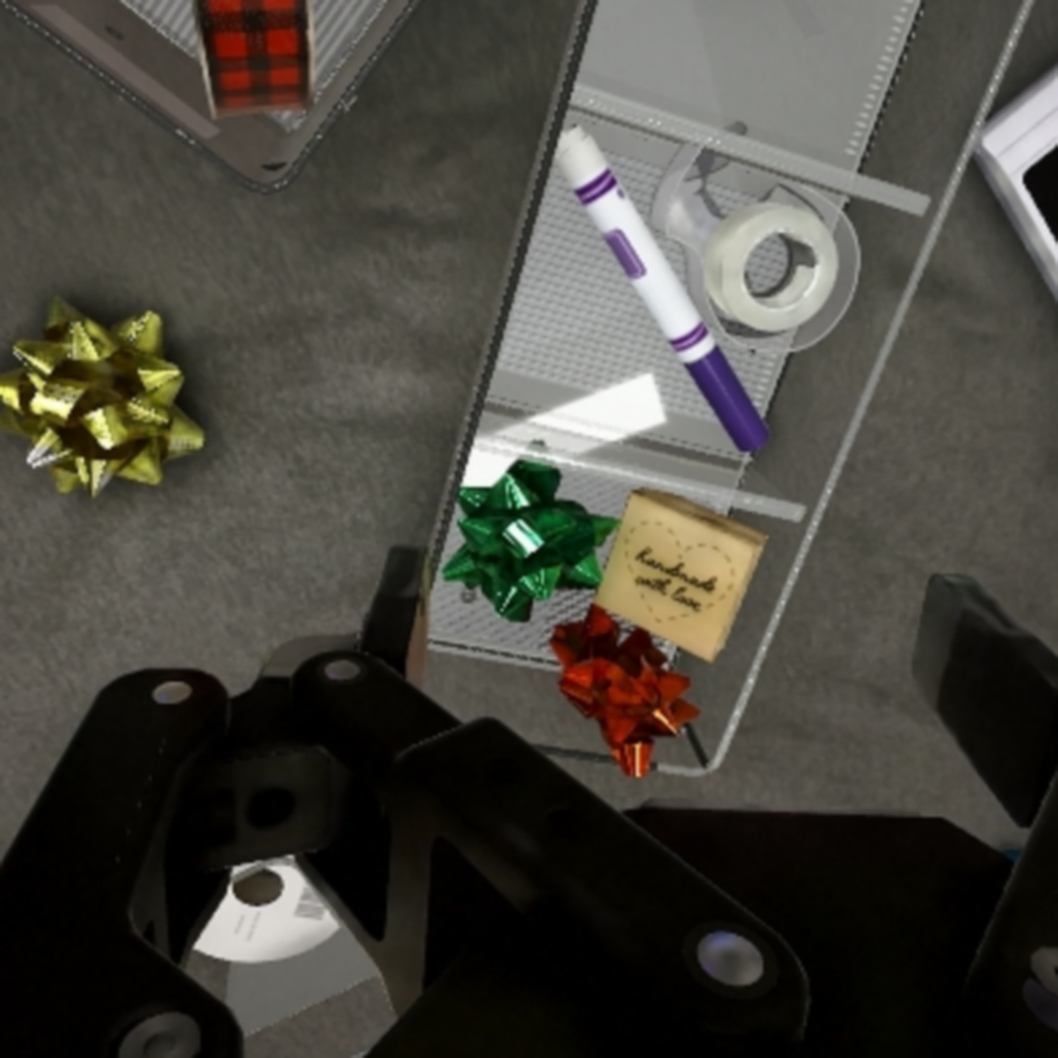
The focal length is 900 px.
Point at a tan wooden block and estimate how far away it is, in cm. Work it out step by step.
Pixel: (664, 542)
Edges: (612, 546), (740, 597)
Size in the image = √((740 - 612)² + (597 - 546)²) = 138 px
Real size ≈ 5.2 cm
Distance = focal length · real size / size in the image = 900 · 5.2 / 138 = 33.9 cm
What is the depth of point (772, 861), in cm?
8.6
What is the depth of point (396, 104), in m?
0.30
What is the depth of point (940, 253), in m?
0.35
